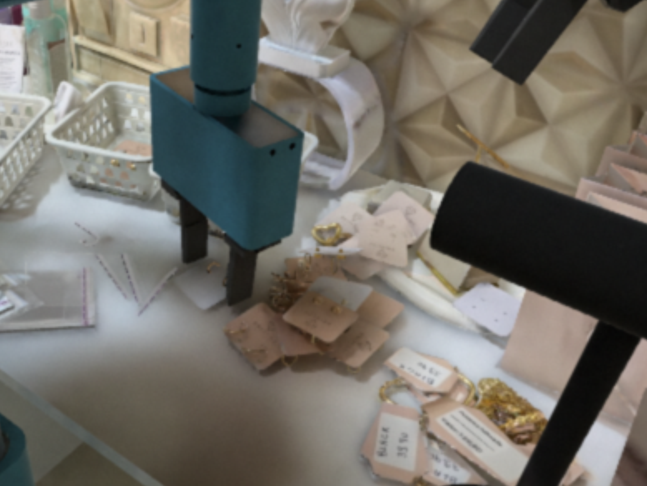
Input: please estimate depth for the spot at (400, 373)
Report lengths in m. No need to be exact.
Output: 0.55 m
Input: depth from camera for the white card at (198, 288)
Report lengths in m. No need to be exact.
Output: 0.60 m
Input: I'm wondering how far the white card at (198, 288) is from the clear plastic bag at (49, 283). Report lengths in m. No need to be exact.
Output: 0.13 m
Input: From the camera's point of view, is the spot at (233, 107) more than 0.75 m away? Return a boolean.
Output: false
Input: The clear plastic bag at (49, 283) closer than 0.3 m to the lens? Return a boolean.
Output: false
